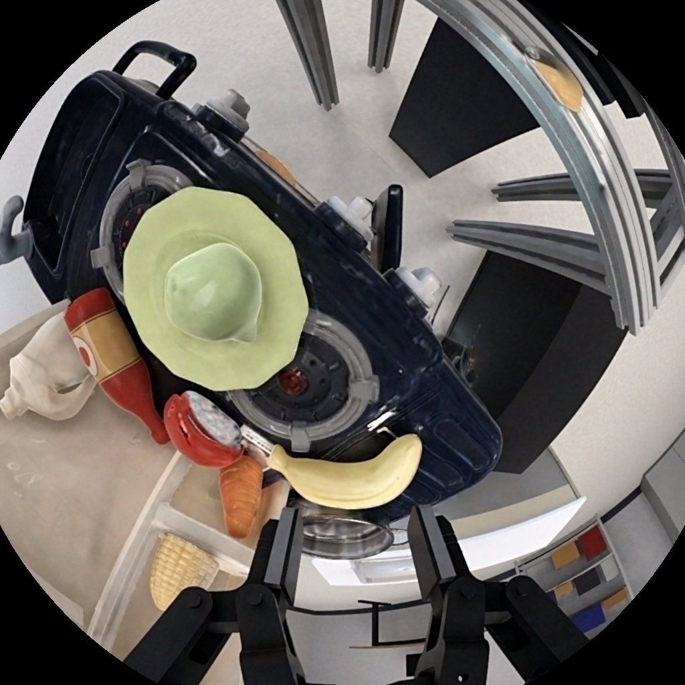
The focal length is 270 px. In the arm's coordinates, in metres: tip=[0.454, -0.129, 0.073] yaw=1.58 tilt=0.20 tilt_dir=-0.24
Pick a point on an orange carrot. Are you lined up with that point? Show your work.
Orange carrot: at (235, 479)
Spot straight below the gripper: (358, 425)
Gap right in the picture ≈ -0.079 m
Gap up in the picture ≈ -0.040 m
Picture right, in the arm's axes = (cos(yaw), sin(yaw)) = (cos(1.58), sin(1.58)) = (-0.009, 1.000)
Picture up, in the arm's axes = (-sin(yaw), cos(yaw)) = (-1.000, -0.009)
Move = gap right * picture right + gap up * picture up = -0.079 * (-0.009, 1.000) + (-0.040) * (-1.000, -0.009) = (0.041, -0.079) m
New position = tip + move = (0.454, -0.129) + (0.041, -0.079) = (0.495, -0.208) m
Distance to move = sqrt(0.041^2 + (-0.079)^2) = 0.089 m
Lined up (within 0.02 m)? 0.089 >= 0.02, so no
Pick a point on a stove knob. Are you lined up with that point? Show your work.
Stove knob: at (419, 285)
Spot straight below the gripper: (358, 425)
Gap right in the picture ≈ 0.027 m
Gap up in the picture ≈ 0.080 m
Picture right, in the arm's axes = (cos(yaw), sin(yaw)) = (cos(1.58), sin(1.58)) = (-0.009, 1.000)
Picture up, in the arm's axes = (-sin(yaw), cos(yaw)) = (-1.000, -0.009)
Move = gap right * picture right + gap up * picture up = 0.027 * (-0.009, 1.000) + 0.080 * (-1.000, -0.009) = (-0.080, 0.026) m
New position = tip + move = (0.454, -0.129) + (-0.080, 0.026) = (0.374, -0.103) m
Distance to move = sqrt((-0.080)^2 + 0.026^2) = 0.084 m
Lined up (within 0.02 m)? 0.084 >= 0.02, so no
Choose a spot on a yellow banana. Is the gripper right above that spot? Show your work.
Yellow banana: at (358, 485)
Spot straight below the gripper: (358, 425)
Gap right in the picture ≈ 0.002 m
Gap up in the picture ≈ -0.027 m
Picture right, in the arm's axes = (cos(yaw), sin(yaw)) = (cos(1.58), sin(1.58)) = (-0.009, 1.000)
Picture up, in the arm's axes = (-sin(yaw), cos(yaw)) = (-1.000, -0.009)
Move = gap right * picture right + gap up * picture up = 0.002 * (-0.009, 1.000) + (-0.027) * (-1.000, -0.009) = (0.027, 0.002) m
New position = tip + move = (0.454, -0.129) + (0.027, 0.002) = (0.481, -0.127) m
Distance to move = sqrt(0.027^2 + 0.002^2) = 0.027 m
Lined up (within 0.02 m)? 0.027 >= 0.02, so no
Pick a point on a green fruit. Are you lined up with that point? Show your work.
Green fruit: at (211, 298)
Spot straight below the gripper: (358, 425)
Gap right in the picture ≈ -0.046 m
Gap up in the picture ≈ 0.087 m
Picture right, in the arm's axes = (cos(yaw), sin(yaw)) = (cos(1.58), sin(1.58)) = (-0.009, 1.000)
Picture up, in the arm's axes = (-sin(yaw), cos(yaw)) = (-1.000, -0.009)
Move = gap right * picture right + gap up * picture up = -0.046 * (-0.009, 1.000) + 0.087 * (-1.000, -0.009) = (-0.087, -0.047) m
New position = tip + move = (0.454, -0.129) + (-0.087, -0.047) = (0.367, -0.176) m
Distance to move = sqrt((-0.087)^2 + (-0.047)^2) = 0.099 m
Lined up (within 0.02 m)? 0.099 >= 0.02, so no
